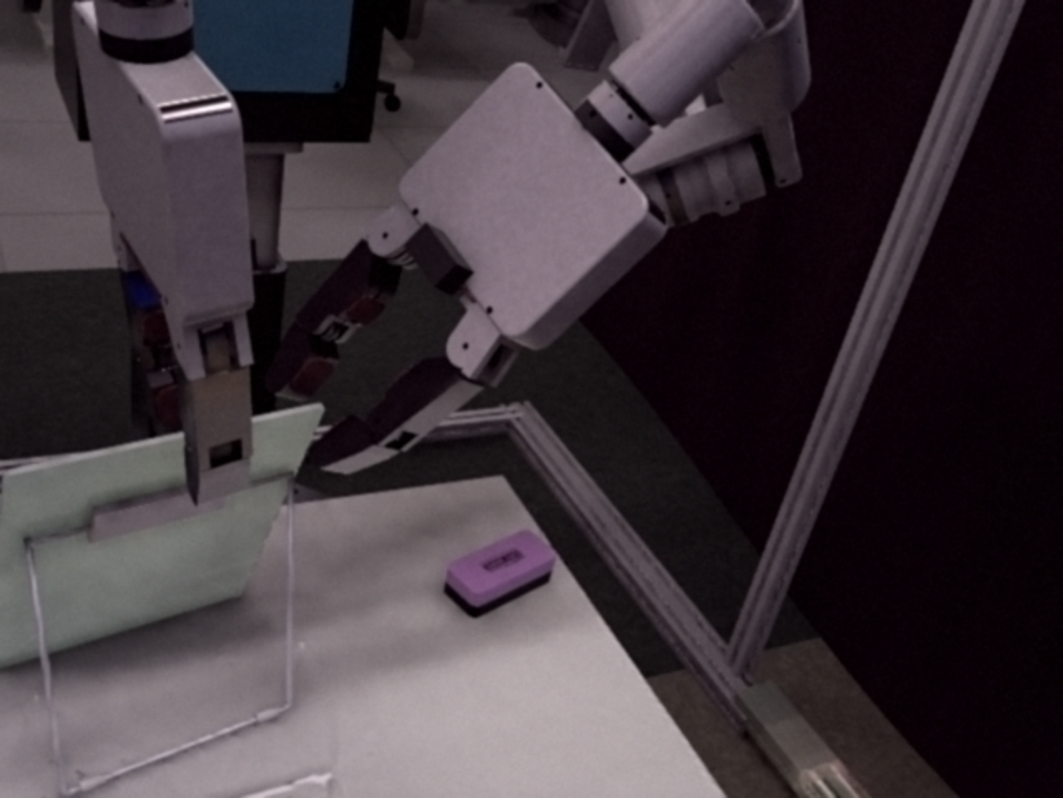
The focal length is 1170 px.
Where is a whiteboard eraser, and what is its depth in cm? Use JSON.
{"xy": [532, 567], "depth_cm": 110.8}
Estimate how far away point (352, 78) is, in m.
1.152
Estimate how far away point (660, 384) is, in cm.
262.7
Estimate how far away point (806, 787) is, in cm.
175.2
